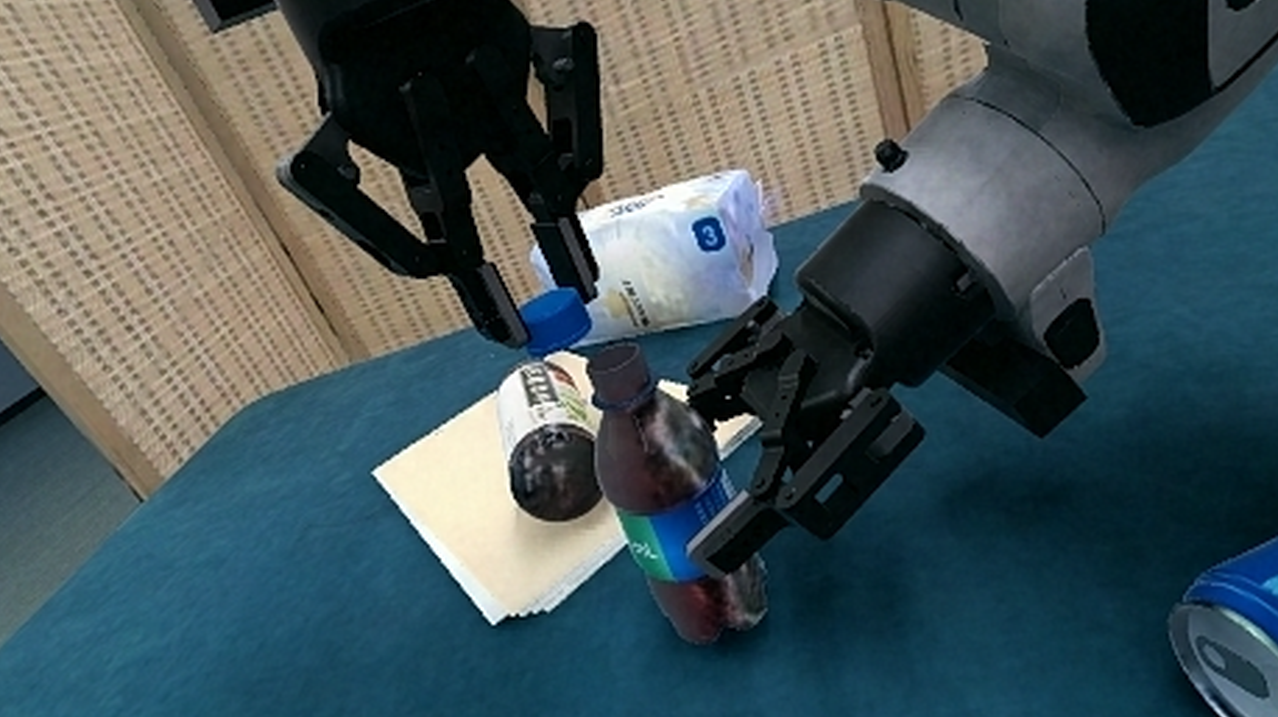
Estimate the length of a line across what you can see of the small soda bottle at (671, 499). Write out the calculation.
True size ≈ 14.6 cm
Edges: (613, 346), (722, 630)
Apparent size = √((722 - 613)² + (630 - 346)²) = 304 px
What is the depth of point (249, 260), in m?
1.179
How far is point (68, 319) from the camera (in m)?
0.865
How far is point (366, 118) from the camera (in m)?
0.254
